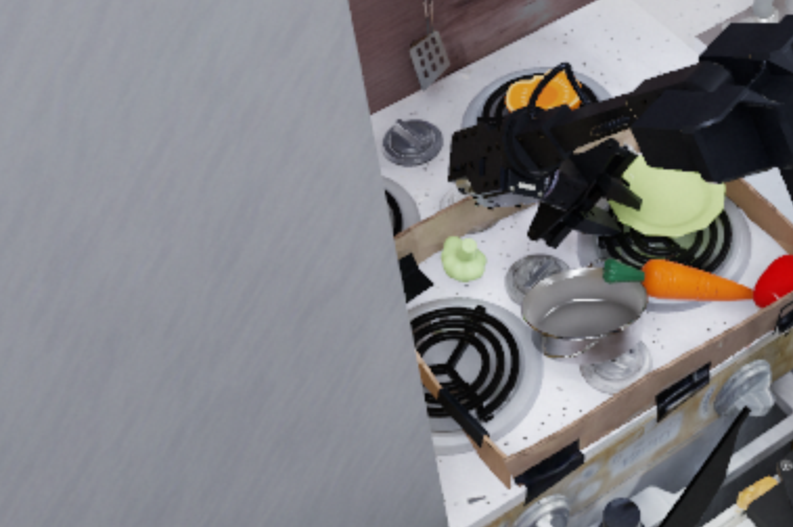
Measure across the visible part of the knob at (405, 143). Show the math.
Actual span: about 5.4 cm
Opposite edges: (381, 143), (443, 143)
Span in pixels = 443 - 381 = 62 px
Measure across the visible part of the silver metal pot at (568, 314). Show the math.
Actual span: about 9.3 cm
Opposite edges: (529, 334), (648, 294)
Span in pixels = sqrt((648 - 529)^2 + (334 - 294)^2) = 126 px
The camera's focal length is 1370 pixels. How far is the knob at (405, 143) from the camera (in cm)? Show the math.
Depth = focal length * actual span / span in pixels = 1370 * 5.4 / 62 = 119.3 cm
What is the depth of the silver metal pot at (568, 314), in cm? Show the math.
Depth = focal length * actual span / span in pixels = 1370 * 9.3 / 126 = 101.1 cm
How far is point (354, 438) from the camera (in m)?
0.760
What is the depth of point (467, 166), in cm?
93.6
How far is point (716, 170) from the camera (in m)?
0.705
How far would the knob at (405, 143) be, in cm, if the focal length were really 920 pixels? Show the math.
Depth = focal length * actual span / span in pixels = 920 * 5.4 / 62 = 80.1 cm
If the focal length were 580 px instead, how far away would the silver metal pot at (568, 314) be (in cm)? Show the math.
Depth = focal length * actual span / span in pixels = 580 * 9.3 / 126 = 42.8 cm
